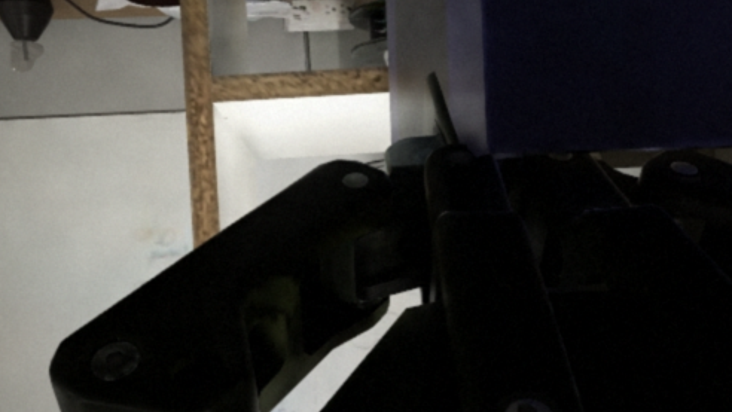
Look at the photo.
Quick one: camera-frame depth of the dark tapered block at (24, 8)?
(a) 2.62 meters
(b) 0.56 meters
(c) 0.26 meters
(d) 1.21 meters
(d) 1.21 meters
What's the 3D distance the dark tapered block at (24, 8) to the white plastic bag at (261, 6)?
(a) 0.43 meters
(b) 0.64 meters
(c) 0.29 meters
(a) 0.43 meters
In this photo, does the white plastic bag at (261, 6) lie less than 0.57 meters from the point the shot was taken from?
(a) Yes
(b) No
(b) No
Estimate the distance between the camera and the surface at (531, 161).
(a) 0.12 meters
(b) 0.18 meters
(a) 0.12 meters
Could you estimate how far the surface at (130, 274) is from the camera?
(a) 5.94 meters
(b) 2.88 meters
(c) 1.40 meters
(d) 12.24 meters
(c) 1.40 meters
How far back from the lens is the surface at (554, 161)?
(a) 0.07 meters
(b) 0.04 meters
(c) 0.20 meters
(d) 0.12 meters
(d) 0.12 meters
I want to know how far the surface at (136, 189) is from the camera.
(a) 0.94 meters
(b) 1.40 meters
(b) 1.40 meters
